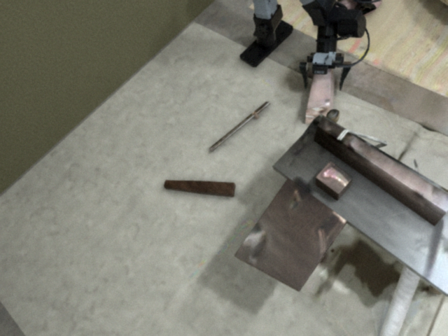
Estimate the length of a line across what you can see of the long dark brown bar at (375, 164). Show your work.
Physical size ≈ 30.2 cm
Endpoints: (318, 124), (445, 213)
Apparent size = √((445 − 318)² + (213 − 124)²) = 155 px
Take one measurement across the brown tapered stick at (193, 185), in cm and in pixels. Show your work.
Physical size ≈ 21.1 cm
Endpoints: (164, 183), (235, 190)
Apparent size = √((235 − 164)² + (190 − 183)²) = 71 px
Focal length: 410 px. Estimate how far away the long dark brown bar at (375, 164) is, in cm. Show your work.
Depth = focal length × physical size / apparent size = 410 × 30.2 / 155 = 79.9 cm
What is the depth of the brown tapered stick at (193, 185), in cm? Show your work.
Depth = focal length × physical size / apparent size = 410 × 21.1 / 71 = 121.8 cm
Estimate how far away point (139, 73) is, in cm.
144.2
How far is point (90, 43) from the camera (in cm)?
124.5
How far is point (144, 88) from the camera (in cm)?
141.0
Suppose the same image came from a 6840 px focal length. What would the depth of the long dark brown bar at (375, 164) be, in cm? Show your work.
Depth = focal length × physical size / apparent size = 6840 × 30.2 / 155 = 1332.7 cm
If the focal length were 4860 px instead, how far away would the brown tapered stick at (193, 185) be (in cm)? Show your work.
Depth = focal length × physical size / apparent size = 4860 × 21.1 / 71 = 1444.3 cm
